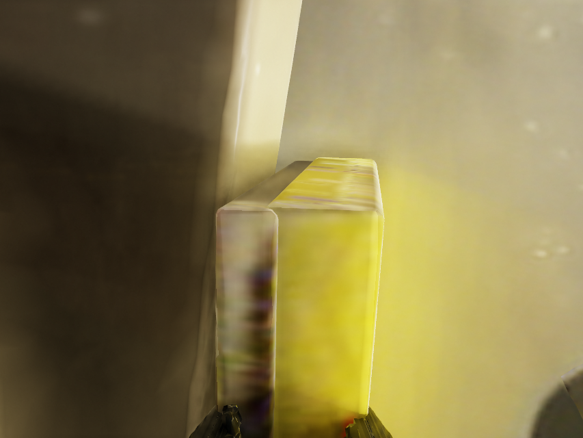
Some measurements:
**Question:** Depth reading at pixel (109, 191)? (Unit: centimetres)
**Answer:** 10.0 cm.

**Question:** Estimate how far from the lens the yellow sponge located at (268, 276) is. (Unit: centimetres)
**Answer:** 7.4 cm.

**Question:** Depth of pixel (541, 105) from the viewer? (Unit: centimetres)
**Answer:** 13.7 cm.

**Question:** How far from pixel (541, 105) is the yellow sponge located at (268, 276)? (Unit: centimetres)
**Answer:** 10.7 cm.

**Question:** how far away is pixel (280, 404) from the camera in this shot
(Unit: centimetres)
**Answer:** 8.2 cm.

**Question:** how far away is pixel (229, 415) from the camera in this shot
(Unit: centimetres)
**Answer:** 7.5 cm.

